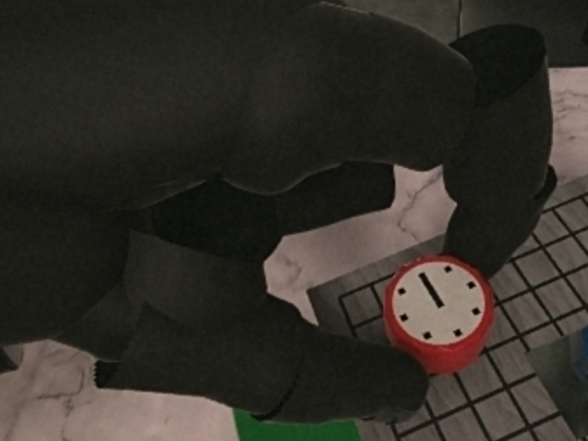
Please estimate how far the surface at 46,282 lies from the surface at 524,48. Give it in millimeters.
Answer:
101 millimeters
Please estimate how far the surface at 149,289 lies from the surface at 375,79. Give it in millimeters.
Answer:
53 millimeters
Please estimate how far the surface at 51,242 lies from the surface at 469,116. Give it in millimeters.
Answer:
76 millimeters
